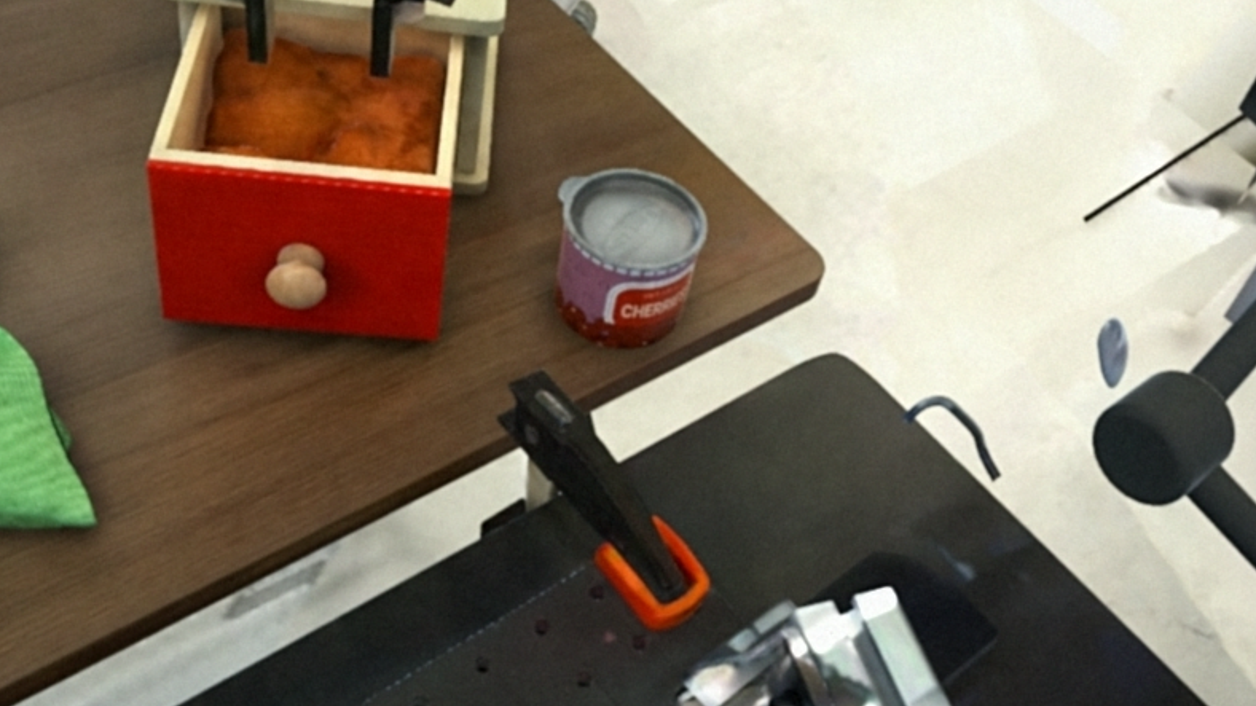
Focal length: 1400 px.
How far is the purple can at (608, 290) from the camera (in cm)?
64.6
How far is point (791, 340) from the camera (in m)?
1.66
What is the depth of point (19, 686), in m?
0.49
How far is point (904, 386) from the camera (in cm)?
165.2
